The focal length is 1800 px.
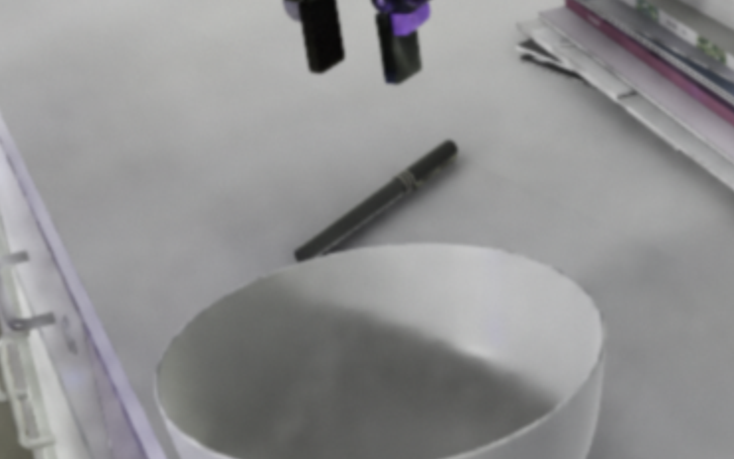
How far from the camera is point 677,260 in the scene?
2.793 feet

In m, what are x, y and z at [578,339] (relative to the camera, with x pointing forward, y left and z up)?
(0.705, -0.083, -0.043)

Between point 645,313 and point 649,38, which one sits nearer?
point 645,313

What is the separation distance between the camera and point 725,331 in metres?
0.79

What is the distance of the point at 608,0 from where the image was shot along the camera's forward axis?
106.8 centimetres

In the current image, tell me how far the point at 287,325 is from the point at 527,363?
101 mm

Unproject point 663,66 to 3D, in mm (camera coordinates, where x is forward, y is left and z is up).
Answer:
(989, -163, 90)

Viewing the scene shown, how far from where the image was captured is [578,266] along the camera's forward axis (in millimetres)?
859

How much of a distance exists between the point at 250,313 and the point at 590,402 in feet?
0.53

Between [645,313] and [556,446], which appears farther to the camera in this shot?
[645,313]

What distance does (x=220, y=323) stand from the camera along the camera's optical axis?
731 millimetres

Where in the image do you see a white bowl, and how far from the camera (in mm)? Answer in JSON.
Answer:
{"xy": [260, 388], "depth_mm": 746}

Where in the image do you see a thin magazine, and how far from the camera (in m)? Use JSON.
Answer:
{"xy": [661, 34], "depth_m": 1.008}

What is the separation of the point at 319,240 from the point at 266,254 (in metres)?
0.03

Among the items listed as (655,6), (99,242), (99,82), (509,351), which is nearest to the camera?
(509,351)

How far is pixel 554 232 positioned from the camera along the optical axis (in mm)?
894

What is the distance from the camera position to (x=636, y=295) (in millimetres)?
826

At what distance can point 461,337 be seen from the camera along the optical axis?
757 millimetres

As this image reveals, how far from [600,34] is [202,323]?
0.42m

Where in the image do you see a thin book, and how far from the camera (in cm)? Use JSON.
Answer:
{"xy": [725, 48], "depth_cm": 95.8}
